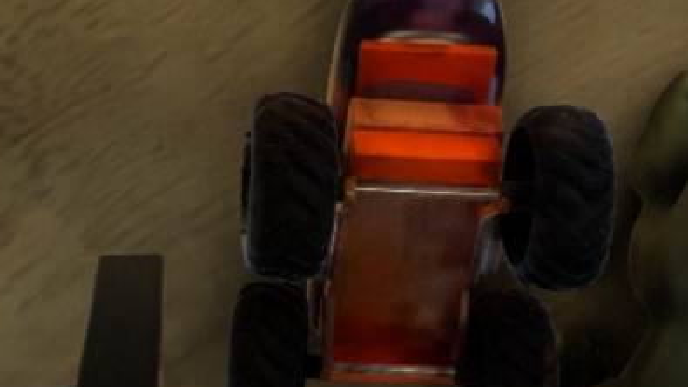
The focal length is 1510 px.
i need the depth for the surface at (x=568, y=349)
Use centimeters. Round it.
28 centimeters
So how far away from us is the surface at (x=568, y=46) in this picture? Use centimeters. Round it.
26 centimeters
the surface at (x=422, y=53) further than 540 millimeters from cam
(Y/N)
N
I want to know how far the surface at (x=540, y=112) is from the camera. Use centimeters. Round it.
23 centimeters
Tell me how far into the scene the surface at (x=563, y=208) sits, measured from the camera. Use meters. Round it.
0.22 meters
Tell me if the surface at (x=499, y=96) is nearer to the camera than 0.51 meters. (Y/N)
Y
